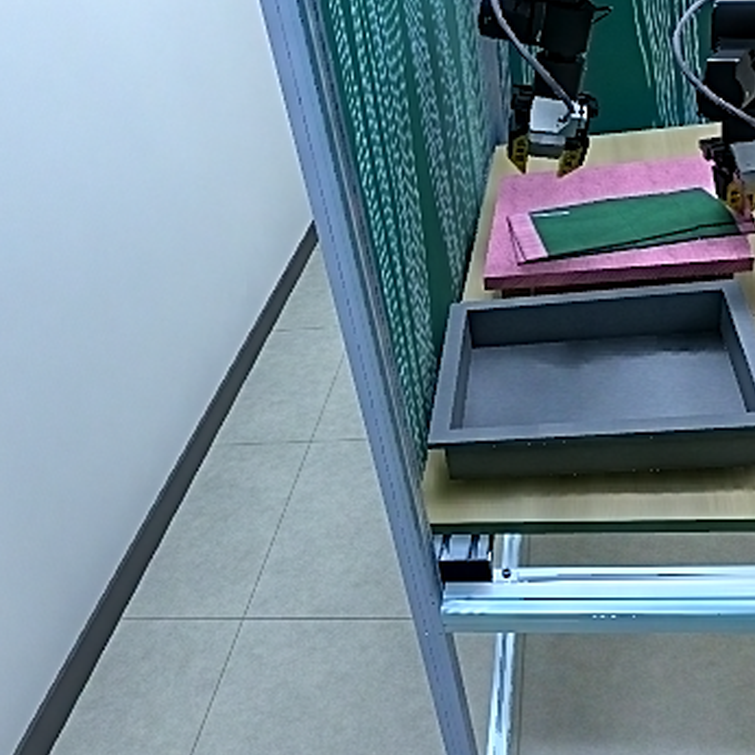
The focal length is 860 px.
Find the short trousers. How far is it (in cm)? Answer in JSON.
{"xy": [666, 225], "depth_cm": 117.8}
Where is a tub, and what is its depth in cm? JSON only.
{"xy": [585, 385], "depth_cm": 103.6}
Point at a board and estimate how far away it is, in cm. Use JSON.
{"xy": [631, 177], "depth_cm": 135.4}
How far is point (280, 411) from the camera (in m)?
2.458
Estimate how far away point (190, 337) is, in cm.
231.2
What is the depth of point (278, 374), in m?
2.625
